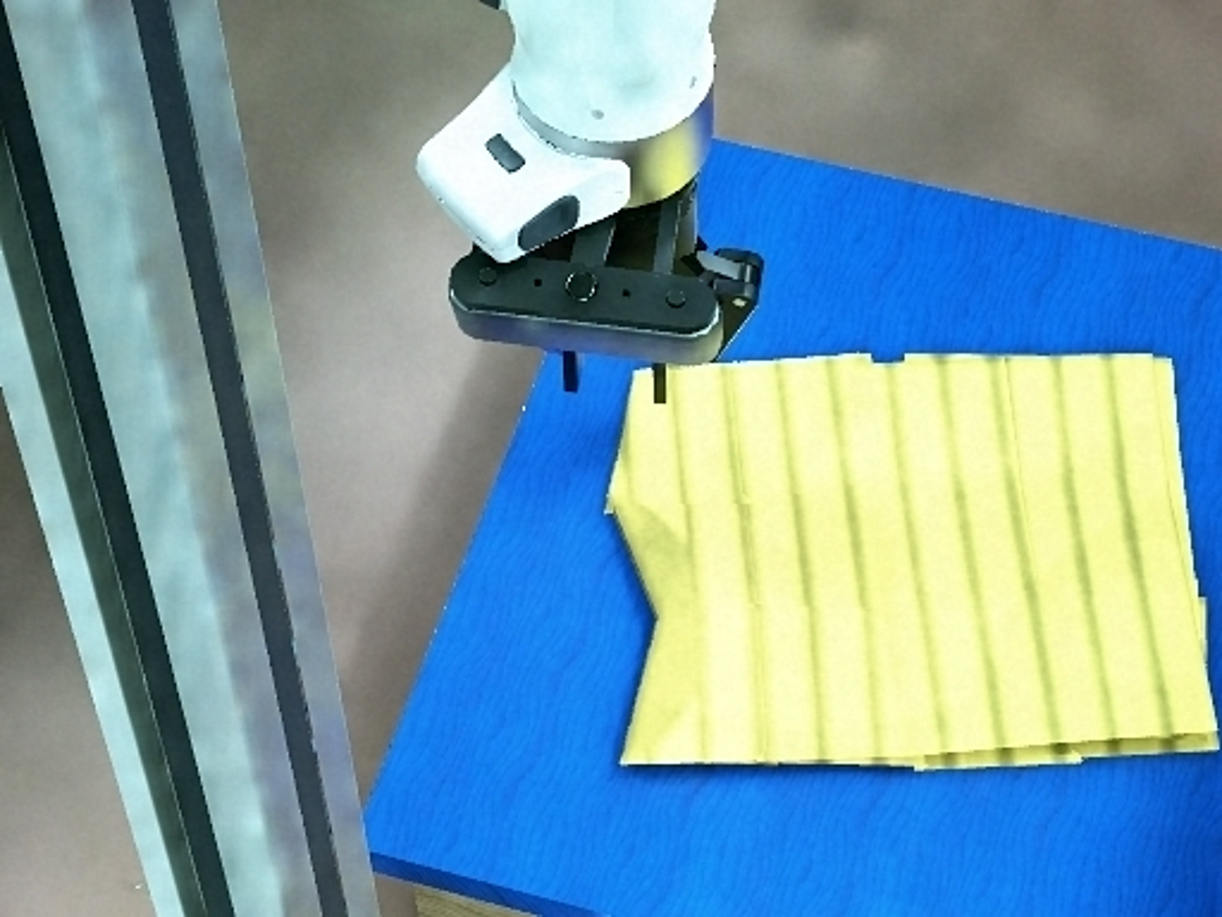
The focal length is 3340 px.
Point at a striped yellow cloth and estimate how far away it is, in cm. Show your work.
Location: (891, 638)
Edges: (637, 574), (1190, 547)
Size in pixels = √((1190 - 637)² + (574 - 547)²) = 554 px
Real size ≈ 26.7 cm
Distance from the camera = focal length · real size / size in pixels = 3340 · 26.7 / 554 = 161.0 cm
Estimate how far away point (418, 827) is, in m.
1.548
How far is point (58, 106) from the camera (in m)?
0.553
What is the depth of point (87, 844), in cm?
165.7
